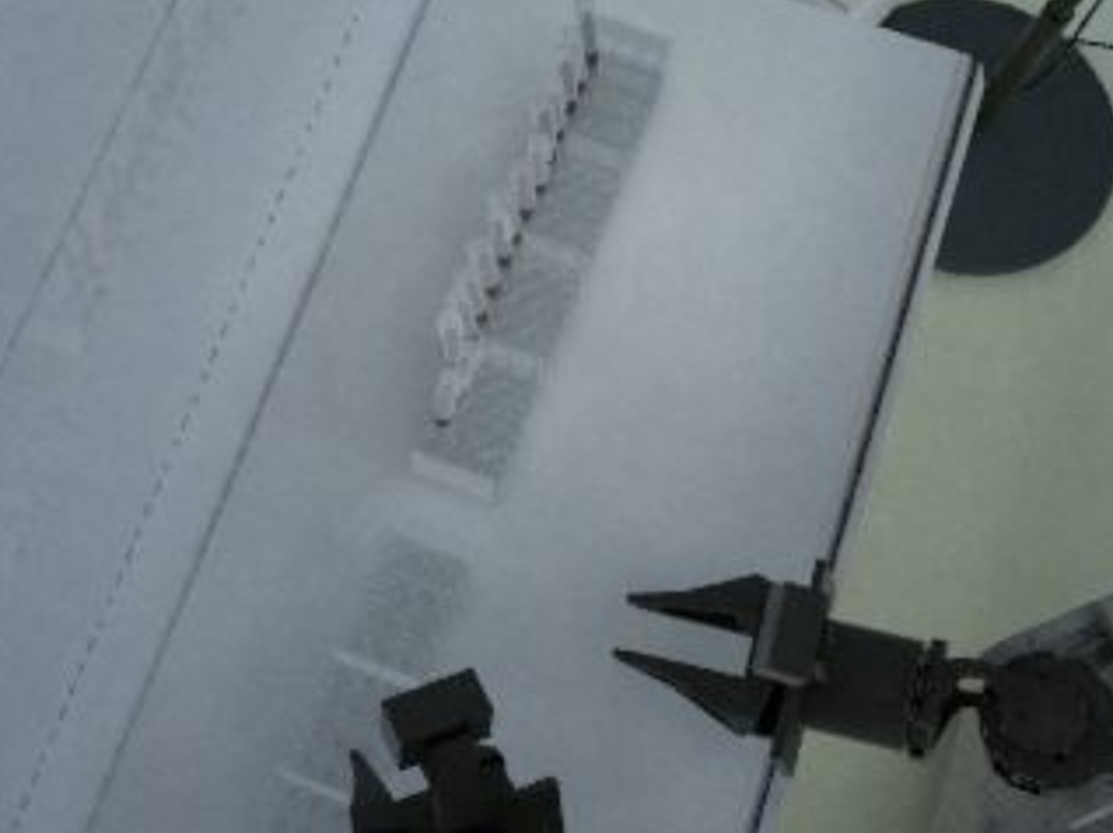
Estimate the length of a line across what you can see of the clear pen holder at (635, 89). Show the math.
Real span ≈ 30.7 cm
Opposite edges: (448, 486), (636, 28)
Apparent span = sqrt((636 - 448)^2 + (486 - 28)^2) = 495 px
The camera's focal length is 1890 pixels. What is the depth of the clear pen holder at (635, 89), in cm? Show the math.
Distance from the camera = focal length * real span / apparent span = 1890 * 30.7 / 495 = 117.2 cm
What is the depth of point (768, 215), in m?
1.187
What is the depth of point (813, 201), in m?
1.191
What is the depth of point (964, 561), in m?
2.292
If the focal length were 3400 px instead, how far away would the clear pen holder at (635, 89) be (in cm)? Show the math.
Distance from the camera = focal length * real span / apparent span = 3400 * 30.7 / 495 = 210.9 cm
